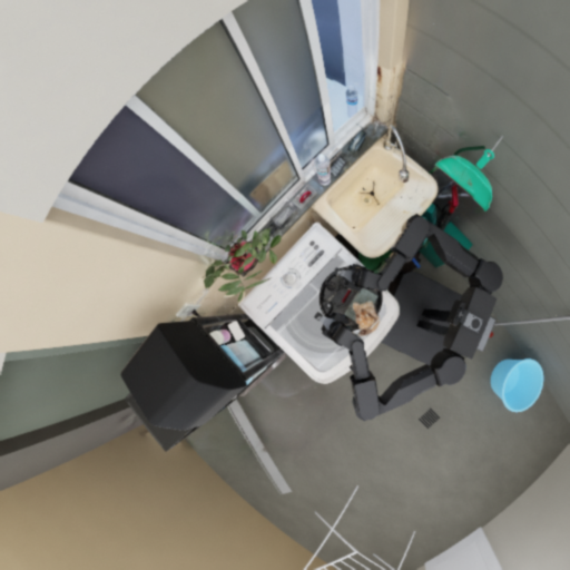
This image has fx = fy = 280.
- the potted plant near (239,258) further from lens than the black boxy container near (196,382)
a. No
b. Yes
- b
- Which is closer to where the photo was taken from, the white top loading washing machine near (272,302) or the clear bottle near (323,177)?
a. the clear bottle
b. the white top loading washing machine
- a
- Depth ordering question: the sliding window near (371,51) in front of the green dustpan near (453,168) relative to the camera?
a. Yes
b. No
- a
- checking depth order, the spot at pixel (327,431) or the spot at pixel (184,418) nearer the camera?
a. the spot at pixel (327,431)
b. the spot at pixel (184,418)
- b
